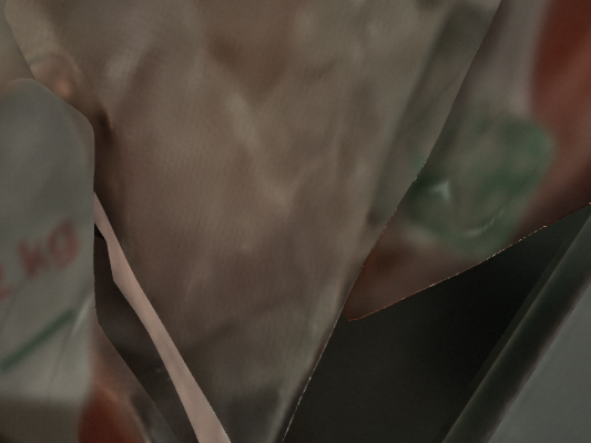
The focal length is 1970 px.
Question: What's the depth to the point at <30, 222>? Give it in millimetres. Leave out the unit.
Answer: 724

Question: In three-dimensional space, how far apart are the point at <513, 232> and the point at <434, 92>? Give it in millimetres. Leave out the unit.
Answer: 64

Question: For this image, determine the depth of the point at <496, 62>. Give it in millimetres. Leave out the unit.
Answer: 681

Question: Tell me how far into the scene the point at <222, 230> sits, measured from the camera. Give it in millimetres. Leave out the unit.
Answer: 717

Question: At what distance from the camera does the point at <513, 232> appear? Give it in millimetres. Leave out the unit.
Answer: 648

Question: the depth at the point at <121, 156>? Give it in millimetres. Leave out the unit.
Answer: 763

